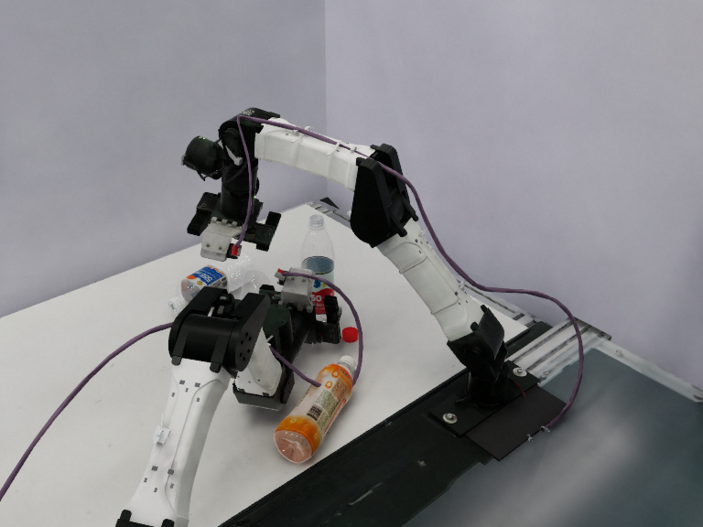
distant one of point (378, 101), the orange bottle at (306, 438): point (378, 101)
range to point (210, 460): 106.6 cm
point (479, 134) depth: 139.7 cm
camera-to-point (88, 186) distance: 142.5 cm
